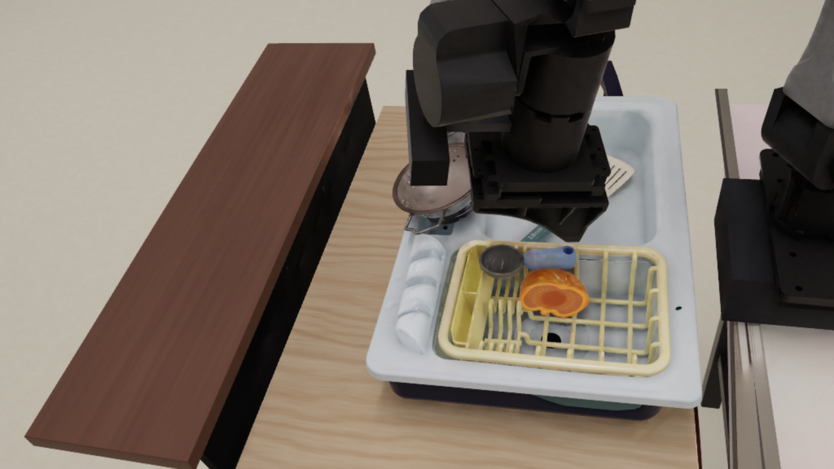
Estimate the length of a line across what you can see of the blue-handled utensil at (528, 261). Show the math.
Real size ≈ 8.7 cm
Edge pixels: (478, 261), (576, 261)
Apparent size = 576 − 478 = 98 px
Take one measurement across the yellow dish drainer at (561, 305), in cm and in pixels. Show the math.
Real size ≈ 18.7 cm
Edge pixels: (447, 298), (669, 313)
Apparent size = √((669 − 447)² + (313 − 298)²) = 223 px
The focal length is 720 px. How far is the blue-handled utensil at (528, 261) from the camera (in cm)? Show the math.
Distance = focal length × real size / apparent size = 720 × 8.7 / 98 = 63.9 cm
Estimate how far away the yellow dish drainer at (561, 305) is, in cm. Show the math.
Distance = focal length × real size / apparent size = 720 × 18.7 / 223 = 60.4 cm
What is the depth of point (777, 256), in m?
0.655
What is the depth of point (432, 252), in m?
0.670
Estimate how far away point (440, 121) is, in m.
0.438
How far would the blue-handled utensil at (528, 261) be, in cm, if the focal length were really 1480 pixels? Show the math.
Distance = focal length × real size / apparent size = 1480 × 8.7 / 98 = 131.4 cm
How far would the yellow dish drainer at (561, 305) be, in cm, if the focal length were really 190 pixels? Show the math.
Distance = focal length × real size / apparent size = 190 × 18.7 / 223 = 15.9 cm
